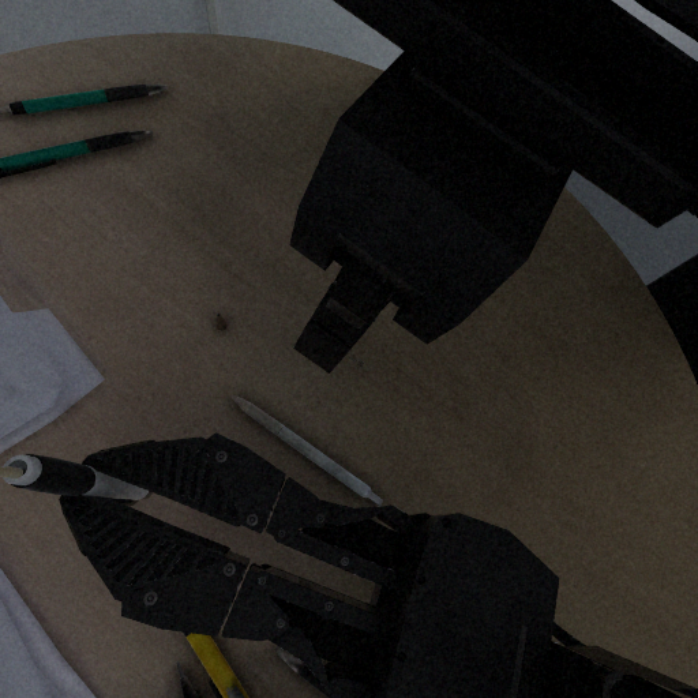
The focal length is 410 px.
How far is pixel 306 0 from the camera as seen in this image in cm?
92.9

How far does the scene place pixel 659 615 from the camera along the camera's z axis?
0.309 metres

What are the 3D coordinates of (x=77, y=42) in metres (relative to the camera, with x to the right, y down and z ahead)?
(-0.279, -0.314, 0.425)

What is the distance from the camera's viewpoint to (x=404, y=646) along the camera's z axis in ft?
0.466

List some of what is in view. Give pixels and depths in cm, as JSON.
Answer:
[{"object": "pale grey-white pen", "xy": [284, 435], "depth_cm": 30.6}, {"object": "black grip sleeve", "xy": [59, 476], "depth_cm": 13.1}, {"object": "green pen", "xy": [48, 101], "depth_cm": 38.0}]

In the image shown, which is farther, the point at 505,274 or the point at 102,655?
the point at 102,655

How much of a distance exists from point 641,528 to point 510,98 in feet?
1.210

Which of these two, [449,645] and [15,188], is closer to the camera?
[449,645]

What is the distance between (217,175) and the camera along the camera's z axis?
0.392 metres

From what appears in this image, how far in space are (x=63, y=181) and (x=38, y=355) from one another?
0.535 ft

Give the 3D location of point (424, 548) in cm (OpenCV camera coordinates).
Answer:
(2.8, 7.5, 15.5)

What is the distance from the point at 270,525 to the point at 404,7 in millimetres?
166

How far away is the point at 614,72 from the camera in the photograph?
4.26 inches

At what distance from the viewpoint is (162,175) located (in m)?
0.383

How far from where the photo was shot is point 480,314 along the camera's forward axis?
38.2 cm

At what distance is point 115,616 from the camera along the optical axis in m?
0.259

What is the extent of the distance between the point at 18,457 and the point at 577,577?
35.6cm

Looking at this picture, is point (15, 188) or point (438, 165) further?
point (15, 188)
